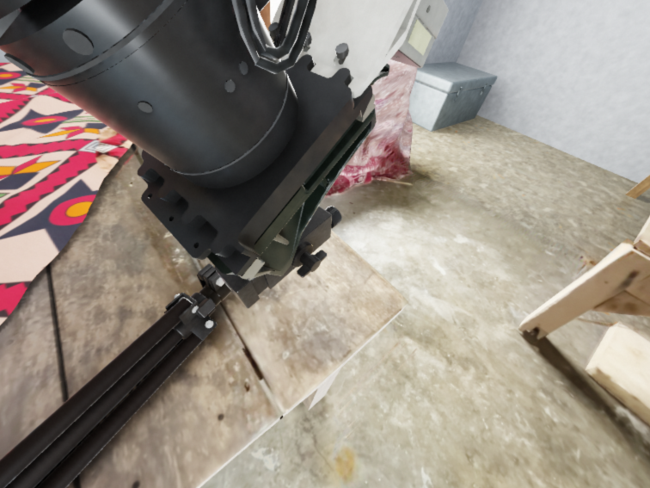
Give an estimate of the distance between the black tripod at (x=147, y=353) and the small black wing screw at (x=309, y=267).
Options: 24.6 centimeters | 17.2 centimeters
17.2 centimeters
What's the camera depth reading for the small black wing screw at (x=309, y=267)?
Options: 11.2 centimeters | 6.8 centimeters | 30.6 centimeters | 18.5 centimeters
18.5 centimeters
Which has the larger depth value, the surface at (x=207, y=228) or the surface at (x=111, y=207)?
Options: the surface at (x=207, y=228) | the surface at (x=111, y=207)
the surface at (x=111, y=207)
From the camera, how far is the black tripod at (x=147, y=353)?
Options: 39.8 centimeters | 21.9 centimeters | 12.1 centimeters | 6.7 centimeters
21.9 centimeters
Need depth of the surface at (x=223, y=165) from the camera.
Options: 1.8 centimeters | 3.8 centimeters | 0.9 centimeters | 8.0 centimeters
8.0 centimeters
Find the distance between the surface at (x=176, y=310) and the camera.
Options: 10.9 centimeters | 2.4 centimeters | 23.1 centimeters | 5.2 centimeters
23.1 centimeters
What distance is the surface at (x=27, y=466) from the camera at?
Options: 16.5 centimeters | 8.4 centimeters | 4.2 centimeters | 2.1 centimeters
16.5 centimeters
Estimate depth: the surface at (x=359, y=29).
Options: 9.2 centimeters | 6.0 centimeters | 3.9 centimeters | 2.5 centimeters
9.2 centimeters
